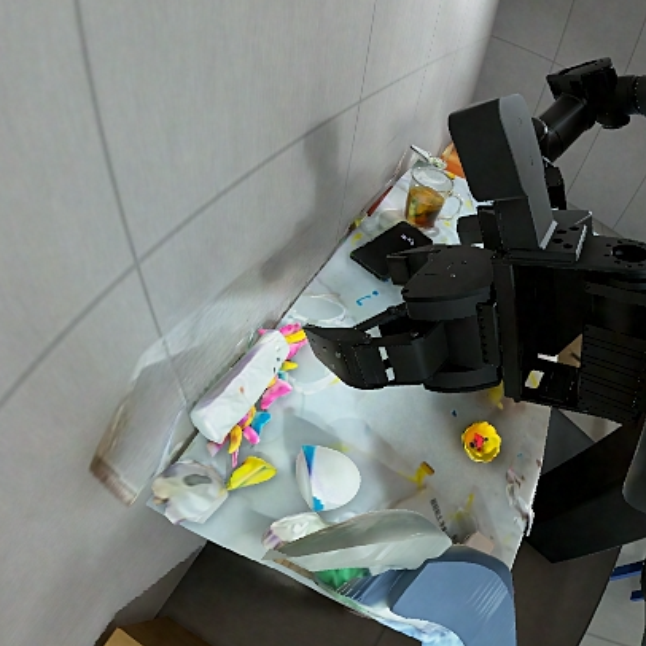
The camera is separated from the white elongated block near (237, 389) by 435mm.
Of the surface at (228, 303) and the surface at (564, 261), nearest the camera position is the surface at (564, 261).
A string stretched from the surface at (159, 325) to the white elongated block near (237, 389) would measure 156mm.
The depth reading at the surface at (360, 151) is 585mm.
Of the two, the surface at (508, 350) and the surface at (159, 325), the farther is the surface at (159, 325).
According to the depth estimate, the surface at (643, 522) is 415mm from the camera.
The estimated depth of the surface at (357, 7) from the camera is 342mm.
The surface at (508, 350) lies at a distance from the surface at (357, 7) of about 394mm.
